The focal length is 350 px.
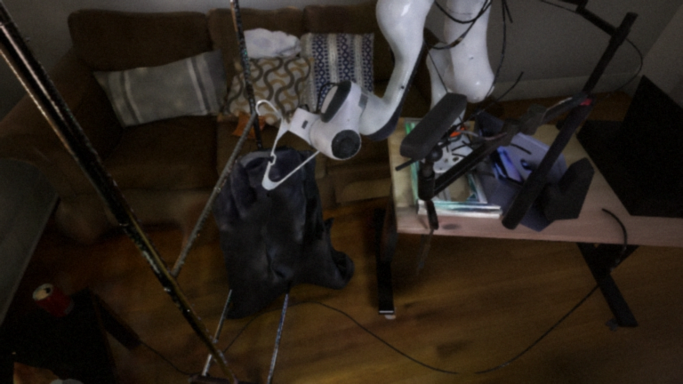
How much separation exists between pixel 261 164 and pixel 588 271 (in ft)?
5.997

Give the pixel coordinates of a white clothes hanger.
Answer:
(272, 185)

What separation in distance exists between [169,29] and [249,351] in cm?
170.6

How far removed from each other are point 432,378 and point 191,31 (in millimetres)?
2122

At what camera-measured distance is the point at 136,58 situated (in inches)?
73.23

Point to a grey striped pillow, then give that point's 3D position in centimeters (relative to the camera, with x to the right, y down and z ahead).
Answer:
[133,87], at (-109.4, -55.1, 183.9)

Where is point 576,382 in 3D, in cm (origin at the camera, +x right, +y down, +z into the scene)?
(100.7, 81.7, 149.4)

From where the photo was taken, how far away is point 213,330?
1.594 metres

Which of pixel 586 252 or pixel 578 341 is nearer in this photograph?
pixel 578 341

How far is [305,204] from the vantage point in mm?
1448

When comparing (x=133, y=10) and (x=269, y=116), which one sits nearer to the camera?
(x=269, y=116)

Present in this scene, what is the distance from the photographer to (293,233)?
1521mm

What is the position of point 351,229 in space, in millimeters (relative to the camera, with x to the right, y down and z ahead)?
(59, 220, 2028)

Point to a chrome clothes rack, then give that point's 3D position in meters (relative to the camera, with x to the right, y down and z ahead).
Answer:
(109,192), at (-0.381, 0.001, 0.574)

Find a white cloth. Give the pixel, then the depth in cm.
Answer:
(291, 46), 188.2 cm

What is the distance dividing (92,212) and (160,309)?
0.614m

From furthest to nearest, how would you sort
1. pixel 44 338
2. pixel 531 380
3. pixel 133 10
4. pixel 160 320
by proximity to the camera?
pixel 133 10 > pixel 160 320 > pixel 531 380 > pixel 44 338

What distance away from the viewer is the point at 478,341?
1.599 m

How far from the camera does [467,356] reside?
1.552 m

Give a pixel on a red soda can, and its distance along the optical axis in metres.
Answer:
[61,306], 1.131 metres

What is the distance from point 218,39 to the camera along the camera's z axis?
1987 millimetres

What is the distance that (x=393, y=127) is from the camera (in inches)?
32.69
